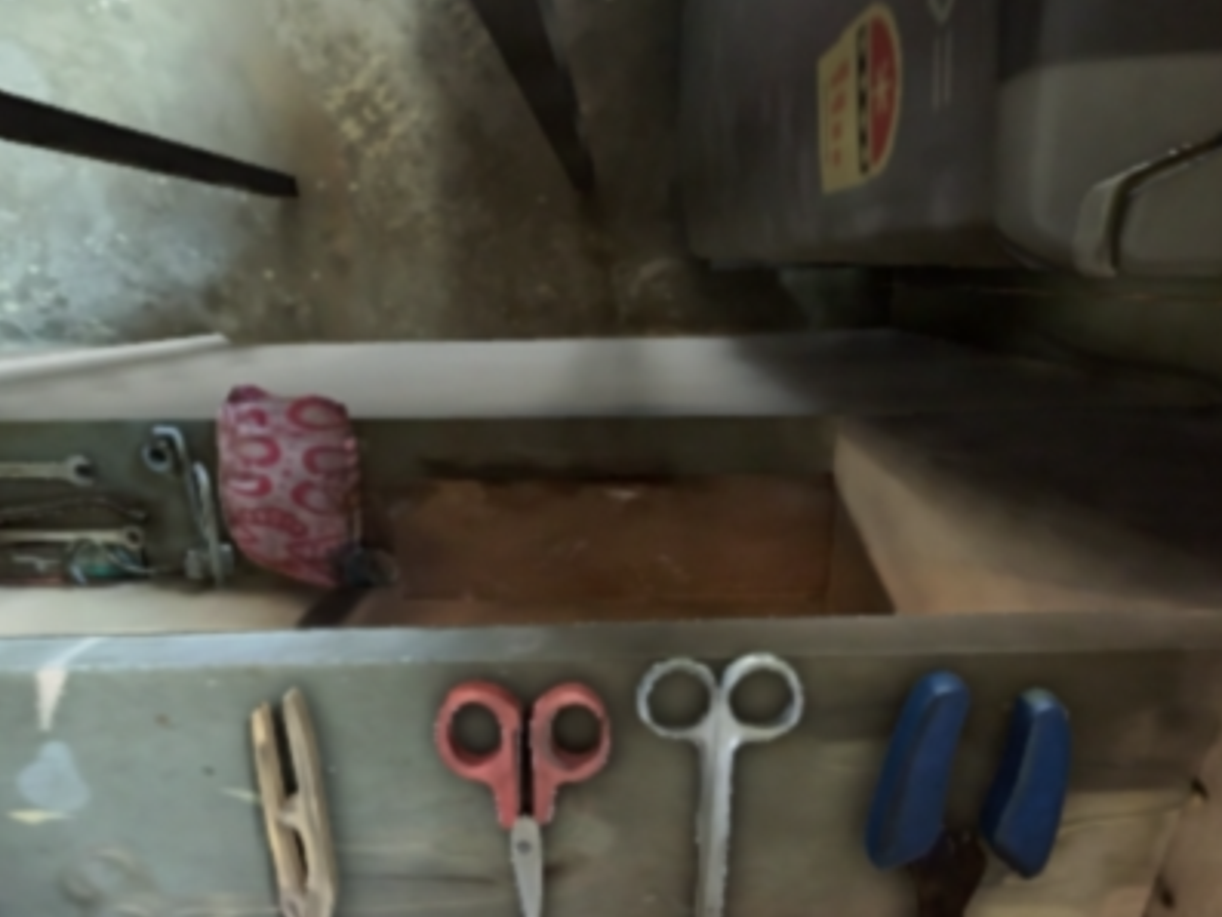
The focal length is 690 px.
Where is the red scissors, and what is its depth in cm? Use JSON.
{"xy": [527, 850], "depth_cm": 27.7}
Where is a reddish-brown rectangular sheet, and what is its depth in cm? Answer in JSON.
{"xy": [494, 524], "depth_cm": 69.5}
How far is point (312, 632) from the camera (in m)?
0.280
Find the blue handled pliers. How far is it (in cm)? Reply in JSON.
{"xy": [931, 856], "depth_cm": 26.9}
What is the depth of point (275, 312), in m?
1.540
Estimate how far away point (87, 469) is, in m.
0.707
